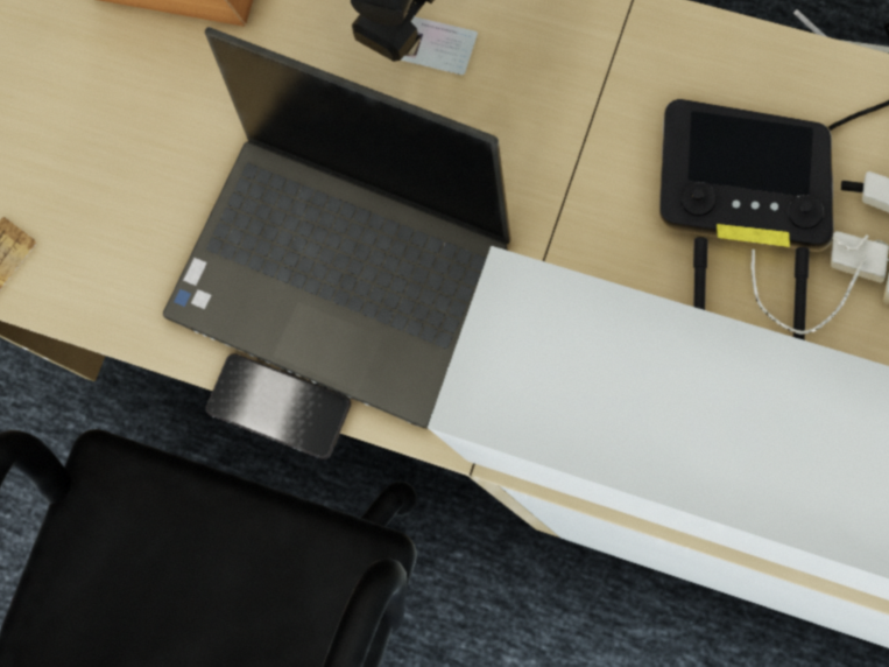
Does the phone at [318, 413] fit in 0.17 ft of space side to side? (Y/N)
N

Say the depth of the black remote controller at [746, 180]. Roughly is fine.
Approximately 6 ft.

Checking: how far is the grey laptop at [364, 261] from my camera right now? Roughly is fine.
I'd say 6 ft.

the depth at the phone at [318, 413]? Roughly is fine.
Depth: 6 ft.

